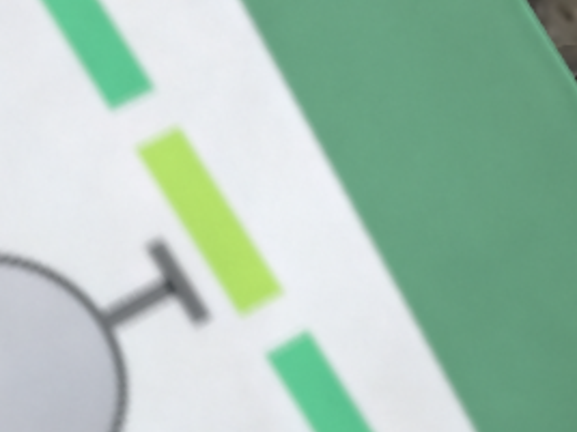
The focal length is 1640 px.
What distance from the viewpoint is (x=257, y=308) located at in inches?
9.82

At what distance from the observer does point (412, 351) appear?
10.07 inches

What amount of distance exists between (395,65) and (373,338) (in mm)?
45

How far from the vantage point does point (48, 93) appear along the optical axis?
0.809 feet

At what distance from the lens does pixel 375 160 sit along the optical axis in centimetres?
26.1

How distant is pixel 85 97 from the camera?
0.248 m

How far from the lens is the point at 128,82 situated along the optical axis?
0.824 feet

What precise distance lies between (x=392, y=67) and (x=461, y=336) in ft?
0.146

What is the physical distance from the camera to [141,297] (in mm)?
244

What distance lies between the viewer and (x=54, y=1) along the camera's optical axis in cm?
25.0

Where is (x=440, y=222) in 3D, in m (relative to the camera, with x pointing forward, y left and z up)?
(0.262, -0.024, -0.001)

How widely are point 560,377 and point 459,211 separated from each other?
3.1 cm

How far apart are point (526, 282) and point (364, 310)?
28 millimetres

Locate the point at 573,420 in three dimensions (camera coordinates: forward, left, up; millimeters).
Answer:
(262, -45, -32)

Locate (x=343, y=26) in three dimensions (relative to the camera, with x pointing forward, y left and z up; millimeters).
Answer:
(265, -9, 30)

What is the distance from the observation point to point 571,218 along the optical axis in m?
0.270
